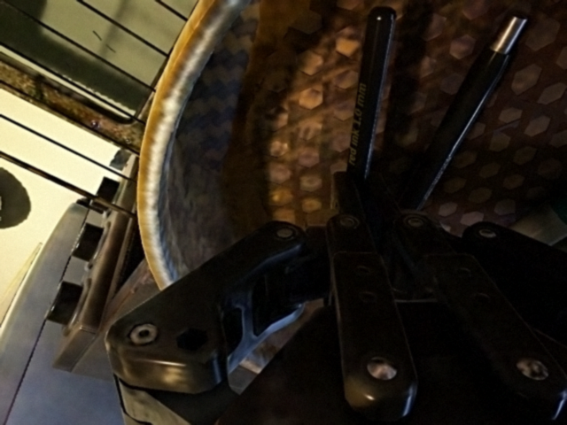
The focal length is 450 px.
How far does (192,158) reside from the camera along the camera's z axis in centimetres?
17.3

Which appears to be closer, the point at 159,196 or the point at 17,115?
the point at 159,196

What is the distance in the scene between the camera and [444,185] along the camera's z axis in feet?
0.670

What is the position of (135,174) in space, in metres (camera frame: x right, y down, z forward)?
(-0.114, -0.029, 0.343)

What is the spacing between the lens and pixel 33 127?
472 mm

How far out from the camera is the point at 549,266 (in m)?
0.109

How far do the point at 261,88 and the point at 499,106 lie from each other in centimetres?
9.3

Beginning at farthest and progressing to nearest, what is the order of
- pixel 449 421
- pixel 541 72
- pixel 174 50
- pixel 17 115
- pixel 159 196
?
pixel 17 115 > pixel 541 72 > pixel 159 196 > pixel 174 50 > pixel 449 421

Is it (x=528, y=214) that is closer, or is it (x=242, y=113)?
(x=242, y=113)

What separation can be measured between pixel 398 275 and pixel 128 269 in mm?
243

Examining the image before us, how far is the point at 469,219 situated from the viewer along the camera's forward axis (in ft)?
0.723

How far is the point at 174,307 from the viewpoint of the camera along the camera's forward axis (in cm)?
9.3

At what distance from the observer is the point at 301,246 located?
0.388ft

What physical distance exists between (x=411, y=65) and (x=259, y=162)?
0.070 m

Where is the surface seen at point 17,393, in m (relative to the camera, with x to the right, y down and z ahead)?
(-0.220, 0.150, 0.369)

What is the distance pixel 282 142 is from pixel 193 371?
118 millimetres

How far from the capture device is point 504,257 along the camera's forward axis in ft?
0.377
